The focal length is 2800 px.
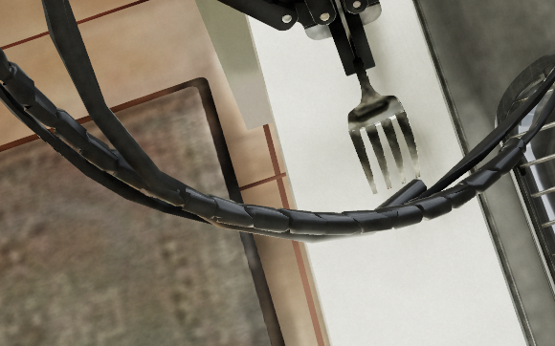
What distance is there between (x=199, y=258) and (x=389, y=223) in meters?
1.596

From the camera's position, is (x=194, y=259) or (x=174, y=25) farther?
(x=174, y=25)

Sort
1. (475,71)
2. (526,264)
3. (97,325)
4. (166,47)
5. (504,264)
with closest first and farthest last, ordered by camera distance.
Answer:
(504,264), (526,264), (475,71), (97,325), (166,47)

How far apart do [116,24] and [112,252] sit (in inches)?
14.24

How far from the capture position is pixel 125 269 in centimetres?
276.7

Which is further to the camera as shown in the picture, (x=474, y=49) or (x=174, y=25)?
(x=174, y=25)

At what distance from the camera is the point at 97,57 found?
302.6 cm

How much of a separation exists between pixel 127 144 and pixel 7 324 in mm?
1704

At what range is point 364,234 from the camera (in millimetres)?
1175

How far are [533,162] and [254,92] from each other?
1144mm

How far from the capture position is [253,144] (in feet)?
9.363

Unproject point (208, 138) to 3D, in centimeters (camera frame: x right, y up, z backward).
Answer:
(-7.1, 3.6, -287.2)

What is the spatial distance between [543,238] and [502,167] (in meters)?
0.471

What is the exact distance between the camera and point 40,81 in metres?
3.024

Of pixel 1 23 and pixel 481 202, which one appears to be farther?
pixel 1 23

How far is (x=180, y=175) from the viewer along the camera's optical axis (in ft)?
9.329

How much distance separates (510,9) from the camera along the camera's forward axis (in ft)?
5.706

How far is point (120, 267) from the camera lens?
2.772 meters

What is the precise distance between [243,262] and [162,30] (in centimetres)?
39.7

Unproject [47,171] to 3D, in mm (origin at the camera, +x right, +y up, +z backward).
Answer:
(-239, 1, -2906)

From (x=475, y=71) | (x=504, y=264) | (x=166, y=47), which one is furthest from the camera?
(x=166, y=47)

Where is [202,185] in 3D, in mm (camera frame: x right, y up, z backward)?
(-76, -13, -2823)

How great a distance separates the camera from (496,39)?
1.739m
